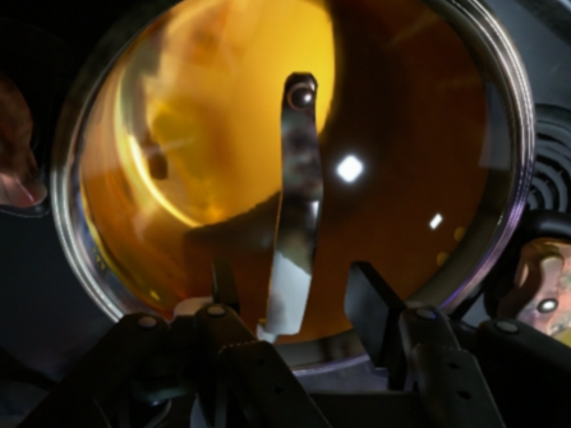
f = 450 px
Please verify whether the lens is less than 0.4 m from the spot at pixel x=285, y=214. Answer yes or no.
Yes.

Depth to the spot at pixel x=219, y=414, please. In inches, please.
The spot at pixel x=219, y=414 sits about 4 in away.

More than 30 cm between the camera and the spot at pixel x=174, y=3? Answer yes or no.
No.

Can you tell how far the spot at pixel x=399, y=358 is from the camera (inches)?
The spot at pixel x=399, y=358 sits about 5 in away.

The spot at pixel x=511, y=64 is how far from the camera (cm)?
The spot at pixel x=511, y=64 sits about 20 cm away.

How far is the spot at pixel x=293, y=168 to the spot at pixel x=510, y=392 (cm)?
My estimate is 9 cm.

